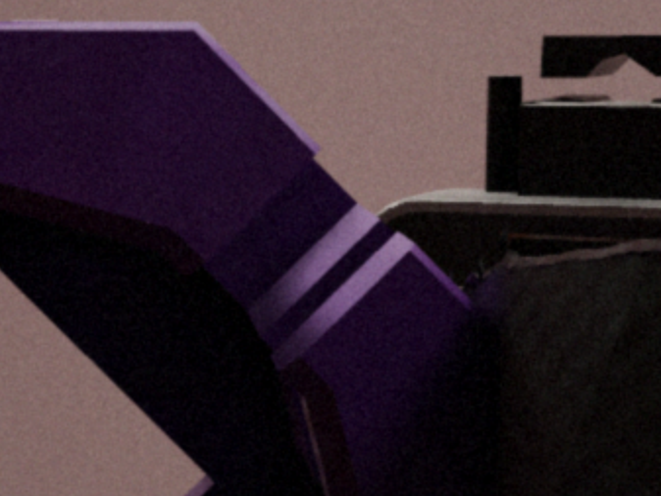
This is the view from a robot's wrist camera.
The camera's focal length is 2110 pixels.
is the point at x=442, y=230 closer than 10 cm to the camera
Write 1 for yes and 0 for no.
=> 0
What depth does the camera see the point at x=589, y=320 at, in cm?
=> Approximately 6.3 cm
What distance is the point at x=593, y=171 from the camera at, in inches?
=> Approximately 8.8 in
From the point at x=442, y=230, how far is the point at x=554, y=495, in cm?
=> Approximately 15.5 cm
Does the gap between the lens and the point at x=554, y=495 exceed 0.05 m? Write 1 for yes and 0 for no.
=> 1
